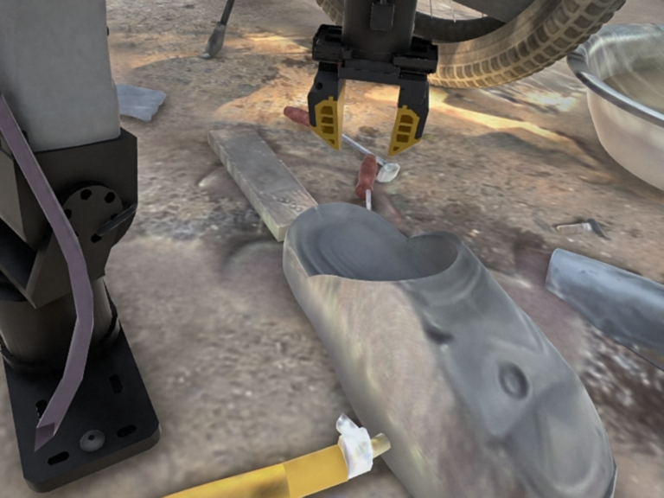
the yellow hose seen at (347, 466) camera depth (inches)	12
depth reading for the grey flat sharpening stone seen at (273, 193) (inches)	20
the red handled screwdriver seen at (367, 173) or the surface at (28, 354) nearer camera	surface at (28, 354)
